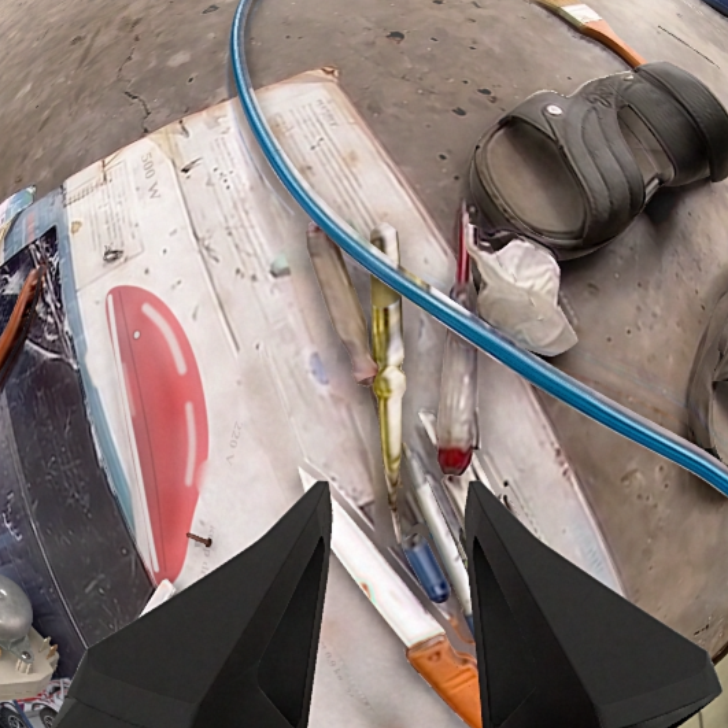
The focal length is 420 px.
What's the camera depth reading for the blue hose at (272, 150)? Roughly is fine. About 8 inches.
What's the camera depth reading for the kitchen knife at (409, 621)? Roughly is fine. About 6 inches.
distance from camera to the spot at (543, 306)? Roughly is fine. About 7 inches.
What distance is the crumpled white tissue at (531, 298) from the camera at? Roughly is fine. About 7 inches.
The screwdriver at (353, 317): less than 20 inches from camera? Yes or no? Yes.
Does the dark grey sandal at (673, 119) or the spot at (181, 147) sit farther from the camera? The spot at (181, 147).
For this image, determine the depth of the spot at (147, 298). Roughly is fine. About 8 inches.
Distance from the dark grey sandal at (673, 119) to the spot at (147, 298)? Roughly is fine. About 11 inches.
